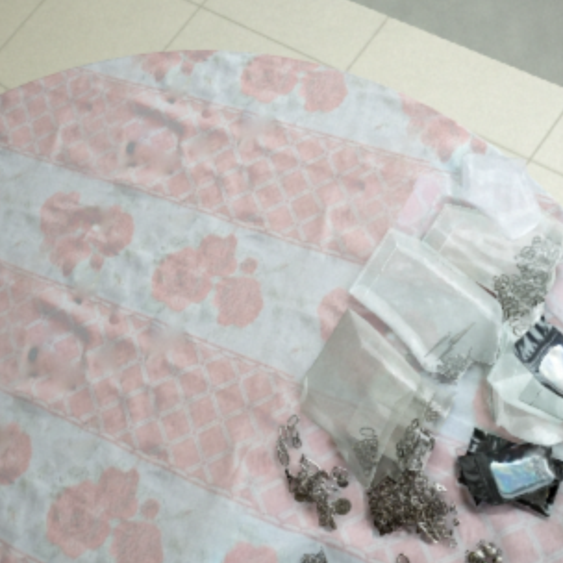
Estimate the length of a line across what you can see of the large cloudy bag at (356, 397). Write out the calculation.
True span ≈ 11.5 cm
Edge pixels: (311, 368), (397, 424)
Apparent span = √((397 - 311)² + (424 - 368)²) = 103 px
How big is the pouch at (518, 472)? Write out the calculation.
True span ≈ 9.0 cm
Edge pixels: (466, 483), (555, 465)
Apparent span = √((555 - 466)² + (483 - 465)²) = 91 px
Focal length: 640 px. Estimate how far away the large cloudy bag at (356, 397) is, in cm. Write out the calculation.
Depth = focal length · true span / apparent span = 640 · 11.5 / 103 = 71.5 cm
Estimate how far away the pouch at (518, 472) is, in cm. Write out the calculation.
Depth = focal length · true span / apparent span = 640 · 9.0 / 91 = 63.3 cm
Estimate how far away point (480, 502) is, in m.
0.659
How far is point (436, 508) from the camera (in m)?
0.665
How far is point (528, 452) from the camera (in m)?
0.659
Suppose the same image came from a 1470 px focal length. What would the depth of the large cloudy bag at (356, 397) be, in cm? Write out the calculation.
Depth = focal length · true span / apparent span = 1470 · 11.5 / 103 = 164.1 cm
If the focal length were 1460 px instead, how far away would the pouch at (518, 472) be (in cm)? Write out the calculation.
Depth = focal length · true span / apparent span = 1460 · 9.0 / 91 = 144.4 cm
